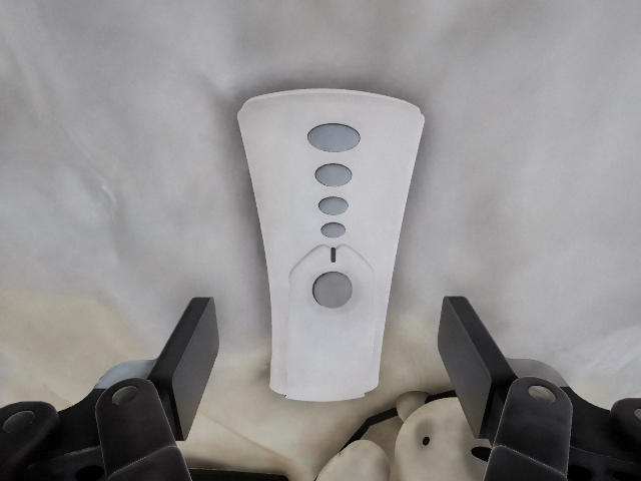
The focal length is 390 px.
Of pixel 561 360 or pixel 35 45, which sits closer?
pixel 35 45

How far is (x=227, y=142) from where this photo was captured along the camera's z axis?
0.466 ft

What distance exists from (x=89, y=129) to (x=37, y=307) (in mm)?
80

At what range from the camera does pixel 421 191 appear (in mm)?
151

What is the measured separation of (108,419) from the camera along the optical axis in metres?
0.076

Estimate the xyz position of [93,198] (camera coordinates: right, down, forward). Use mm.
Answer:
(-83, -15, 142)

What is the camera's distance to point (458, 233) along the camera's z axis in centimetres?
16.3

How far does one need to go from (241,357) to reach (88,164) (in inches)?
3.91

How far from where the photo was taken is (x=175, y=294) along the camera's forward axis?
151 millimetres

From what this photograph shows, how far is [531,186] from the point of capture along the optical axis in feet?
0.494

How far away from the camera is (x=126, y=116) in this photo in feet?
0.419

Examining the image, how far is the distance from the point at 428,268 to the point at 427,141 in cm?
5.4

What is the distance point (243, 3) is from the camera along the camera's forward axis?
125 mm

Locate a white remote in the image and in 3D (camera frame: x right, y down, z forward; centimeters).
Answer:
(361, 146), at (1.3, -2.9, 11.9)

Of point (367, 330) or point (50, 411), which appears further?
point (367, 330)

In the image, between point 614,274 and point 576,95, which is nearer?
point 576,95

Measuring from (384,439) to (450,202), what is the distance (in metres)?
0.137

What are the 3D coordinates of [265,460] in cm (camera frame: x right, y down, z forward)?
(-3.1, 12.6, 22.0)
